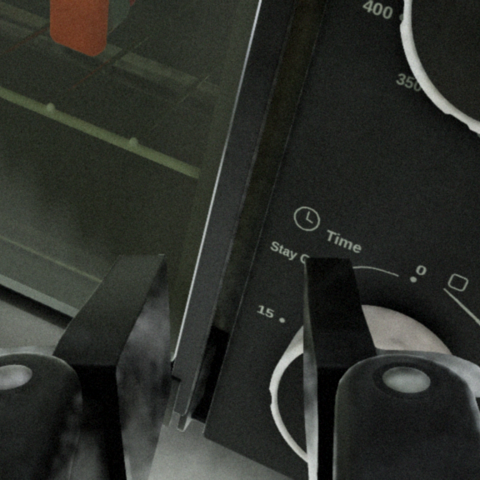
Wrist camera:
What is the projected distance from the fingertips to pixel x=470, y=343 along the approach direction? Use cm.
Approx. 5 centimeters.
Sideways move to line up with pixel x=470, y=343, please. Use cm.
Right: 5 centimeters.
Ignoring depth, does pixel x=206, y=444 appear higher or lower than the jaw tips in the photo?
Lower.
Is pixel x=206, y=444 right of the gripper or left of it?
Left.
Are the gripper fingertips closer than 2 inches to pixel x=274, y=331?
No.
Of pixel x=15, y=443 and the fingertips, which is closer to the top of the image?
The fingertips.
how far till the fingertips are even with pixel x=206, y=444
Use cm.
Approx. 10 centimeters.
